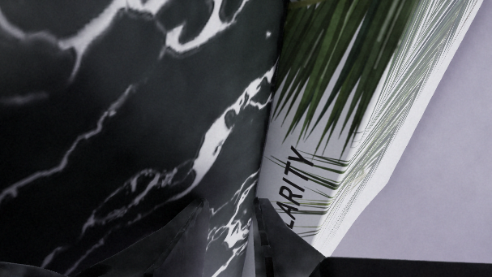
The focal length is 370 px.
how much further does the gripper need to advance to be level with pixel (433, 63)
Roughly is fine.
Approximately 0.09 m
Tell me which way, left or right, the TCP should go for pixel (433, 63).
Right
Given the gripper's current pointing direction, how far ahead of the fingertips is pixel (465, 6)? Roughly is fine.
Approximately 0.10 m
Estimate the left/right move needed to align the gripper with pixel (338, 109). Roughly is fine.
0.04 m right
If I wanted my jaws lined up with pixel (465, 6), how far would I slide sideways? Roughly is fine.
0.11 m right
